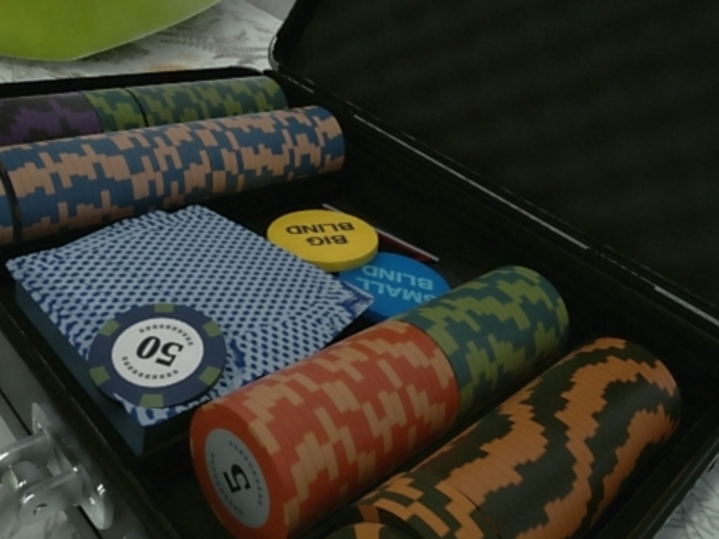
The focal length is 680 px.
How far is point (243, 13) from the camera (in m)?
0.644
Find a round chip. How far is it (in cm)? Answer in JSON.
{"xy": [151, 345], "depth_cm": 20.2}
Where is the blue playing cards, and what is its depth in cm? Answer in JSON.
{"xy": [207, 263], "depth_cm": 24.8}
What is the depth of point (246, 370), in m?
0.206
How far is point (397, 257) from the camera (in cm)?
30.5
